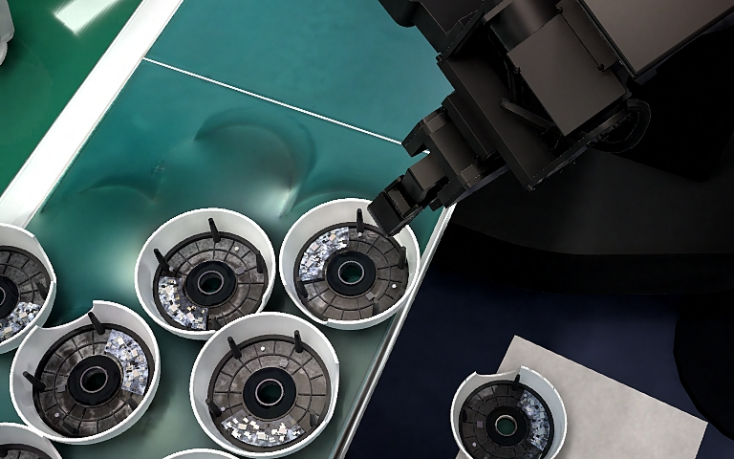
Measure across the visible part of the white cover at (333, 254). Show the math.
True size: about 12.1 cm
Edge pixels: (291, 227), (405, 301)
Size in the image = sqrt((405 - 291)^2 + (301 - 227)^2) = 136 px
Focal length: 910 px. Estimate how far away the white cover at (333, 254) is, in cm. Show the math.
Depth = focal length * true size / size in the image = 910 * 12.1 / 136 = 81.0 cm
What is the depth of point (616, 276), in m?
1.390
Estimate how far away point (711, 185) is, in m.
1.386
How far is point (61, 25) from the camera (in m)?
0.960
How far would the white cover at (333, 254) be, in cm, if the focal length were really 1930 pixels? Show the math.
Depth = focal length * true size / size in the image = 1930 * 12.1 / 136 = 171.7 cm
